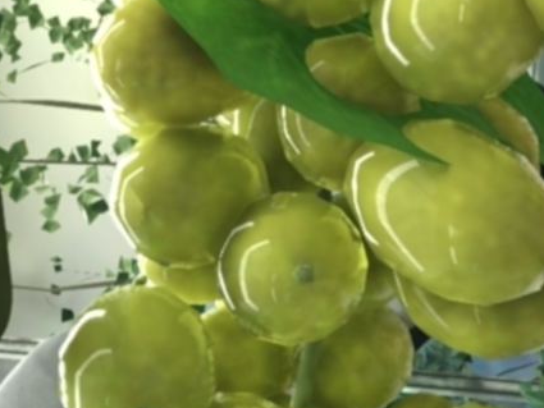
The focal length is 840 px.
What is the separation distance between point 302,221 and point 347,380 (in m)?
0.042

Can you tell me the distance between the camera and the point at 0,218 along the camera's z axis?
11.1 centimetres

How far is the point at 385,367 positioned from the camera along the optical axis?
0.131 meters

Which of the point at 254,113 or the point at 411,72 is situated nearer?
the point at 411,72

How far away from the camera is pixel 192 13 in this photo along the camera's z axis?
9.2 centimetres

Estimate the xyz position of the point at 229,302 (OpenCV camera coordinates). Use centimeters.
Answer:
(-0.5, 1.2, 10.1)

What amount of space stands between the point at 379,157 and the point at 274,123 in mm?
32

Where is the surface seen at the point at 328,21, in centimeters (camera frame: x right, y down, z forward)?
(0.7, -2.2, 9.8)

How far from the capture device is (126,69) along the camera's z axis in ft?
0.320

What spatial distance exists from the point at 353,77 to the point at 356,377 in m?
0.053

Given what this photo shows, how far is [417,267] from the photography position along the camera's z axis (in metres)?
0.089

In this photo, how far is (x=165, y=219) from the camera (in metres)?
0.098

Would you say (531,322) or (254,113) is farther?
(254,113)

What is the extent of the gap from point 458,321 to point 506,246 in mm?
25

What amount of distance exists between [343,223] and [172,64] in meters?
0.028

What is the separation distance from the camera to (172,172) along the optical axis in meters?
0.098

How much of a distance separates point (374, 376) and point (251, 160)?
0.140 ft

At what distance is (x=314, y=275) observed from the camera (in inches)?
3.64

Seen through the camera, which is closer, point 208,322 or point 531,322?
point 531,322

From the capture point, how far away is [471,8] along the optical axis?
0.250 ft

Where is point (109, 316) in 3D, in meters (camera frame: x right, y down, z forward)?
(-0.019, 0.013, 0.097)
